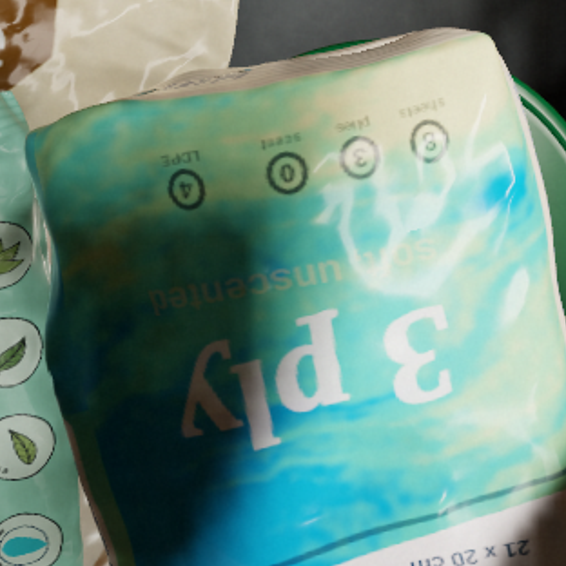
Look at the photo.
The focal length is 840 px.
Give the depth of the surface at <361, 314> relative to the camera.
around 3.4in
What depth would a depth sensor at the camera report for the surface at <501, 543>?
around 3.7in
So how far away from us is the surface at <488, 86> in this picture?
around 3.2in
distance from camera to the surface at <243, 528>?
around 3.8in
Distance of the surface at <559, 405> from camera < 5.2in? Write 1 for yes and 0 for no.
1
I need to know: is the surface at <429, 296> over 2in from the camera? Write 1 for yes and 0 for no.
1
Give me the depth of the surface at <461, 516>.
around 3.7in
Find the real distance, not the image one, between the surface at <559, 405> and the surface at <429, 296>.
around 0.8in
